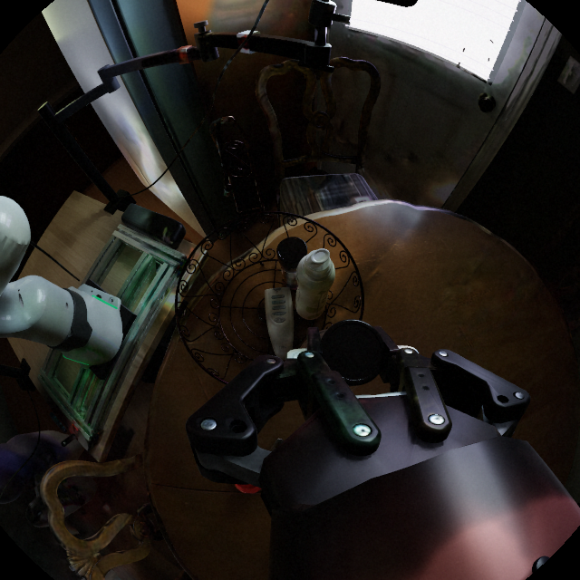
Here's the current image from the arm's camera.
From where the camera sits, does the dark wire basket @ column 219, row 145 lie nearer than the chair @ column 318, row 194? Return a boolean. true
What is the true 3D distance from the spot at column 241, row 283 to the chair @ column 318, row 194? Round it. 0.61 m
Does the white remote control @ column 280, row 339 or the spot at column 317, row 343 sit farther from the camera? the white remote control @ column 280, row 339
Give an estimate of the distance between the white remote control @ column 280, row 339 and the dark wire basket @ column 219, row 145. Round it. 0.34 m
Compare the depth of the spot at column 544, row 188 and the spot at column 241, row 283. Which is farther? the spot at column 544, row 188
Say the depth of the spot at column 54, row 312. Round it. 0.29 m
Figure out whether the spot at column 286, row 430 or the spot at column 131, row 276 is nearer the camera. the spot at column 286, row 430
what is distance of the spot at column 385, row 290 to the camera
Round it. 0.51 m
